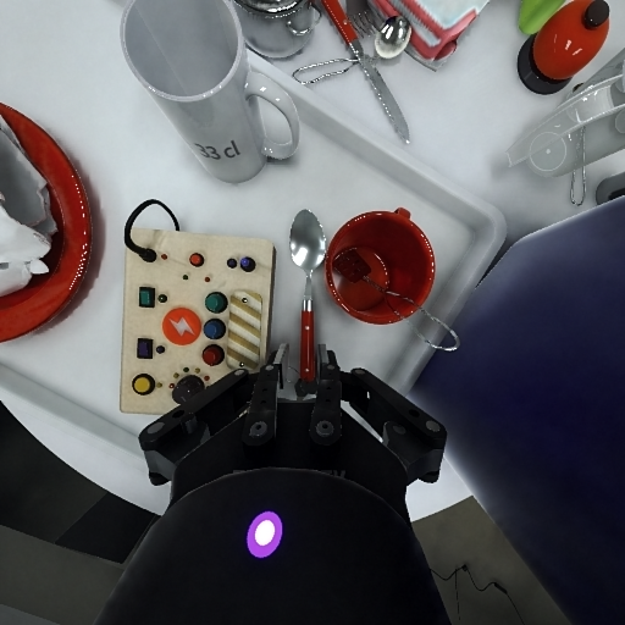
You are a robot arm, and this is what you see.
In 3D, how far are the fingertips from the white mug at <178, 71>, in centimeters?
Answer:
27.1cm
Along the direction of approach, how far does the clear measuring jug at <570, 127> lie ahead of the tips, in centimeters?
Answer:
5.1cm
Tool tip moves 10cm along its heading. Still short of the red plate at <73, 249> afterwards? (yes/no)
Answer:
No
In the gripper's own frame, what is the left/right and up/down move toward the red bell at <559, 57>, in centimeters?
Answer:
27.2cm to the right, 28.9cm up
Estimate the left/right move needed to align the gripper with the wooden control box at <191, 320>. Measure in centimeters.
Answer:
11.9cm to the left
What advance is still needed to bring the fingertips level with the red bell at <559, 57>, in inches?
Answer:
4.4in
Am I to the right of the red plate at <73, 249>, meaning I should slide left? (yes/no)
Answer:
Yes
